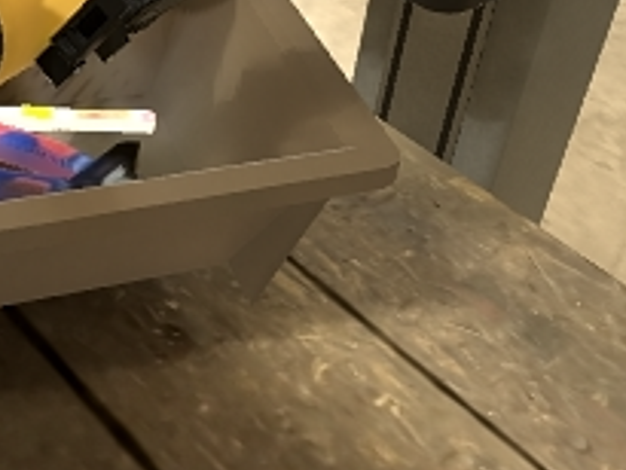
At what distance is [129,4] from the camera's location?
1.555 feet

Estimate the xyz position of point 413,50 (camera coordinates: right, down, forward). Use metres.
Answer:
(0.098, -0.181, 1.042)

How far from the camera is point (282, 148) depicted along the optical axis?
1.947 feet

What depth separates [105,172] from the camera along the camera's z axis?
629 millimetres

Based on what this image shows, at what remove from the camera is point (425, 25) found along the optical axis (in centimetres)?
101.8

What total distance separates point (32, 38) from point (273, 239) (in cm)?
17.1

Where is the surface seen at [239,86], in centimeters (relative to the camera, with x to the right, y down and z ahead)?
(-4.4, -9.0, 64.1)

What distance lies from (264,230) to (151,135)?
0.144 meters

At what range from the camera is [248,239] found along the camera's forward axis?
60.3cm

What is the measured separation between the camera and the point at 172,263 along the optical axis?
1.962ft

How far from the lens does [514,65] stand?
96.8 cm

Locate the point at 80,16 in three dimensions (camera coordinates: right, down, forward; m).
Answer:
(-0.109, -0.102, 0.489)

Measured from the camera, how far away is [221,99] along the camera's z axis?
656 mm

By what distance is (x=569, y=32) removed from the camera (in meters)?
0.987

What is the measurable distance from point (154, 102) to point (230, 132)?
0.109 meters
